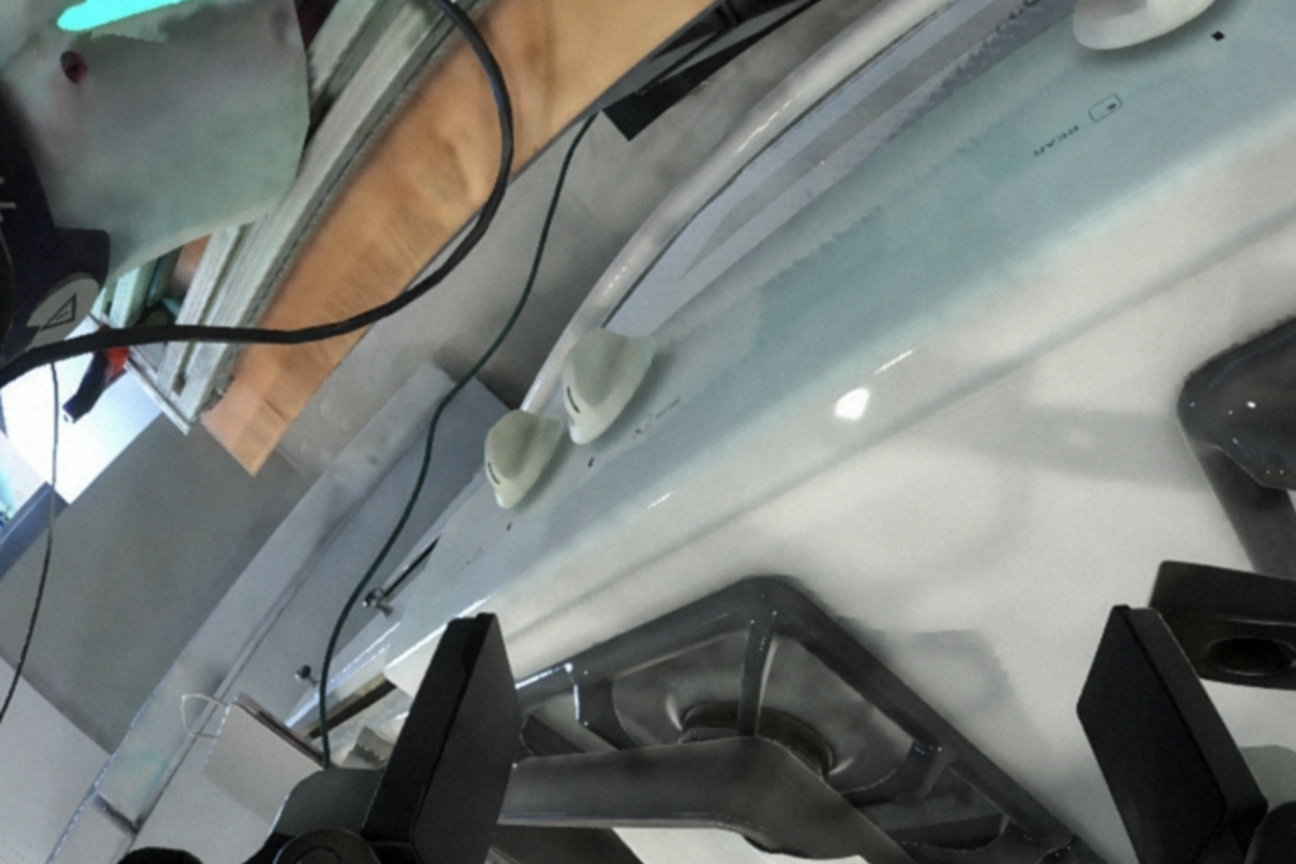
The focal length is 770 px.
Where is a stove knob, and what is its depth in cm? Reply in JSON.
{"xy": [514, 465], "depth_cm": 35.5}
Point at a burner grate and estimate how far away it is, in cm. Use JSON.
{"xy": [691, 630], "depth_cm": 29.2}
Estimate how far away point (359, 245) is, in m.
0.310
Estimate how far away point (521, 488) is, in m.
0.349
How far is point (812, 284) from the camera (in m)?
0.234
